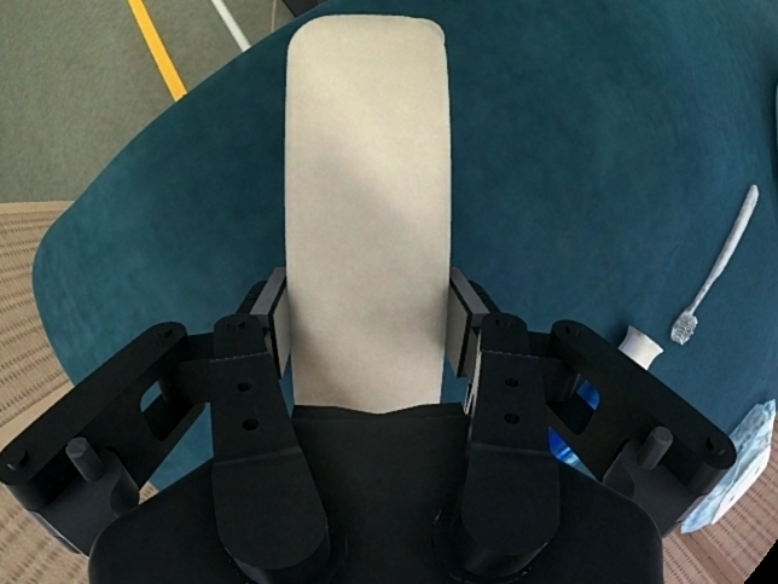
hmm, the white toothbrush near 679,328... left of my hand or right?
Confirmed: right.
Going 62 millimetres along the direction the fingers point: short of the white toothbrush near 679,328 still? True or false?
False.
